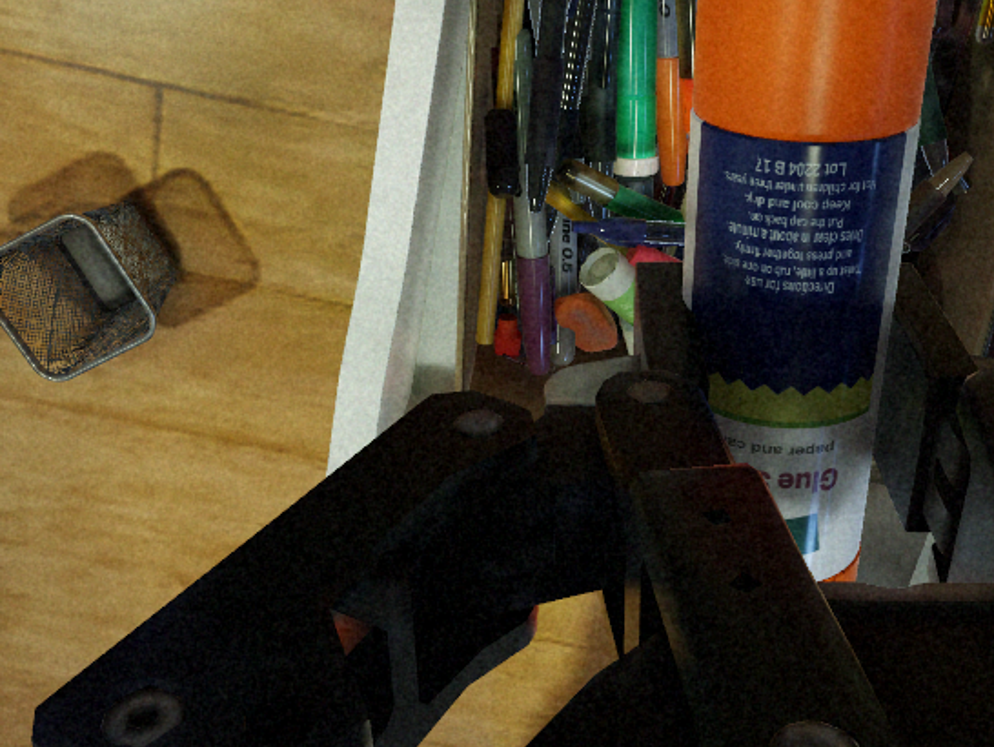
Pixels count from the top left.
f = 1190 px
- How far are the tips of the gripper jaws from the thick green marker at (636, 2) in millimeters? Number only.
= 309
